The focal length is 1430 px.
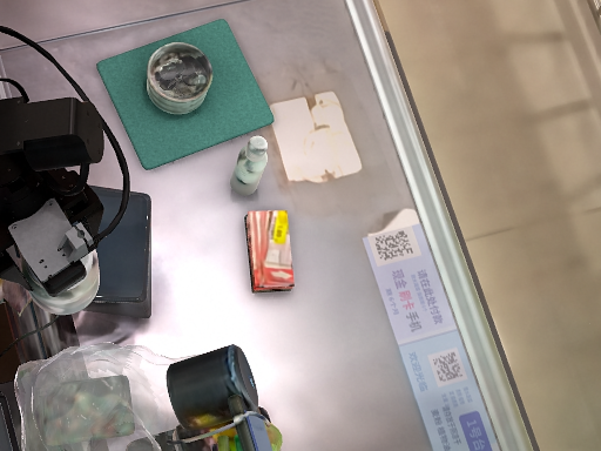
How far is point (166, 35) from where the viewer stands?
6.101 feet

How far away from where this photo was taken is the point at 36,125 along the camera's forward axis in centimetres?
125.8

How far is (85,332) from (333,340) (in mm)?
303

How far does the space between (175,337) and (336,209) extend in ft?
0.87

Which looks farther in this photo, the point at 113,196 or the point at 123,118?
the point at 123,118

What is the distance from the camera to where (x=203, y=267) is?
5.791ft

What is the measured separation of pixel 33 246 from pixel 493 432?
27.22 inches

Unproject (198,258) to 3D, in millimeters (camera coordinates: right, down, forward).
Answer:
(-125, 41, 1768)

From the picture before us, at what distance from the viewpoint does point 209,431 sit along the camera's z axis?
1455 mm

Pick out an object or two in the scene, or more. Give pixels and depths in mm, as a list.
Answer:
- small pale bottle (251, 170): 1723 mm
- green mat (157, 135): 1805 mm
- round grey container (174, 62): 1807 mm

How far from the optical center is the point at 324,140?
1849mm

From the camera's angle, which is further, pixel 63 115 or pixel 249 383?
pixel 249 383

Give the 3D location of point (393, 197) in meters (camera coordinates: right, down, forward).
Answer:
(0.120, -0.035, 1.839)

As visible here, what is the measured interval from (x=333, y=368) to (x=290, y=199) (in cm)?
22.4

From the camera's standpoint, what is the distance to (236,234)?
1787 mm

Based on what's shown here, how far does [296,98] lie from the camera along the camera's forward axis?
1.86m

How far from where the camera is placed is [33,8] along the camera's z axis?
1.85 metres

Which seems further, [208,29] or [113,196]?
[208,29]
